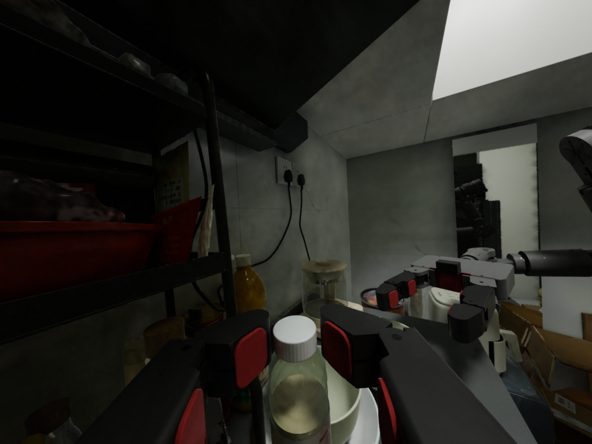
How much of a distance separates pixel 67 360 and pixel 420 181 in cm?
134.3

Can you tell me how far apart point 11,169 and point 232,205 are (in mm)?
288

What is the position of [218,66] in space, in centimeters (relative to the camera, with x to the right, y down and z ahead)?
(-12.6, -25.1, 29.9)

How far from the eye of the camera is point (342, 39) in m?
0.330

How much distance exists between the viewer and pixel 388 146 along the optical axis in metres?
1.057

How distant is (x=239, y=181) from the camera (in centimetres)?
45.6

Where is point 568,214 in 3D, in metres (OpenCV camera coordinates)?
(1.164, -0.033, 0.789)

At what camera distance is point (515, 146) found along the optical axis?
33.54 inches

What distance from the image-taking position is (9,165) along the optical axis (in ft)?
0.557

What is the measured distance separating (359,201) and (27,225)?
4.148 feet

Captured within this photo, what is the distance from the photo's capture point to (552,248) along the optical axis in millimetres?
815

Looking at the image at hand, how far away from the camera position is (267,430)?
0.287m

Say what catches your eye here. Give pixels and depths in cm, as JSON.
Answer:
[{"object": "dark yellowish rectangle", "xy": [172, 190], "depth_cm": 24.1}]

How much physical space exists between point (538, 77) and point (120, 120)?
1.036 metres

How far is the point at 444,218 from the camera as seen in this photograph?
1.002 m

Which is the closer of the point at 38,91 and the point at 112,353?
the point at 38,91

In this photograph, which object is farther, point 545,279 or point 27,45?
point 545,279

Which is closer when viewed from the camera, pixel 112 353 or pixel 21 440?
pixel 21 440
